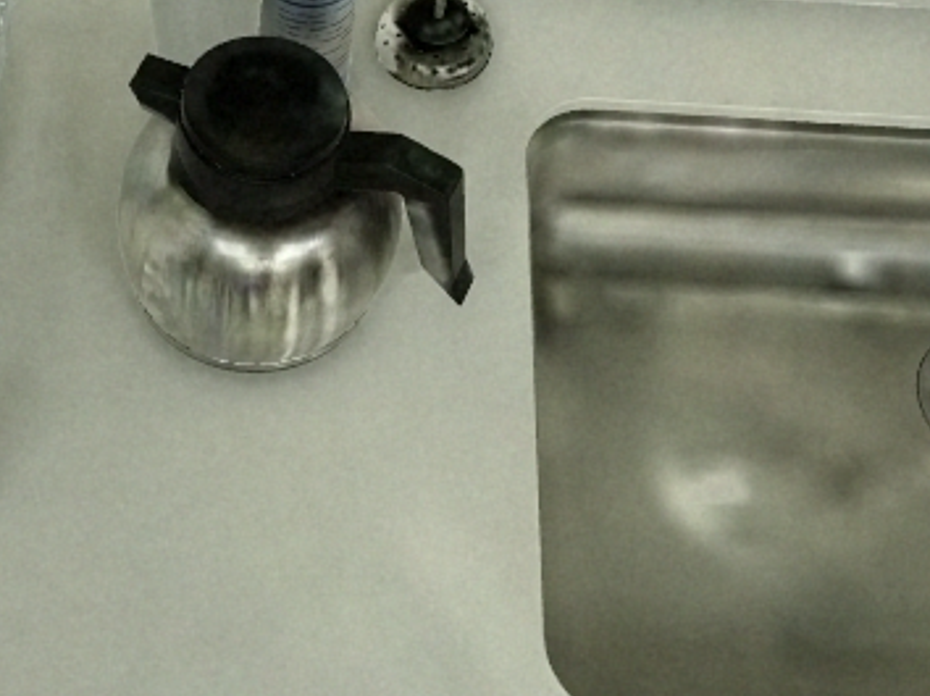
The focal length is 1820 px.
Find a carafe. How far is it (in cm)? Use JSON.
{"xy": [311, 232], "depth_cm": 101.0}
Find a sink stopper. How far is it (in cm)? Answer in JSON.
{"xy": [434, 24], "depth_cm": 121.8}
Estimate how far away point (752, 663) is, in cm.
117.8
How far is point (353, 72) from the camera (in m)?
1.229
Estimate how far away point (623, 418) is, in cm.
126.3
